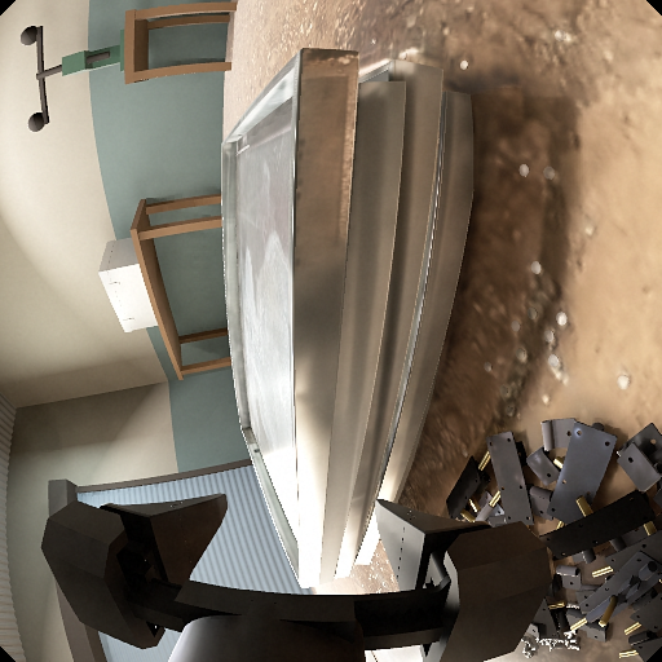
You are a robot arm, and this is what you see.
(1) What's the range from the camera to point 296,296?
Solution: 0.161m
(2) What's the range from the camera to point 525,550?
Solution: 0.069m
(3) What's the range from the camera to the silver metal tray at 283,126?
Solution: 0.219m
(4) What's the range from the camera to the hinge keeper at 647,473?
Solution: 0.084m
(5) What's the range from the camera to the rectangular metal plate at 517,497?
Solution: 0.177m
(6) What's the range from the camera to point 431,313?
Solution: 0.238m
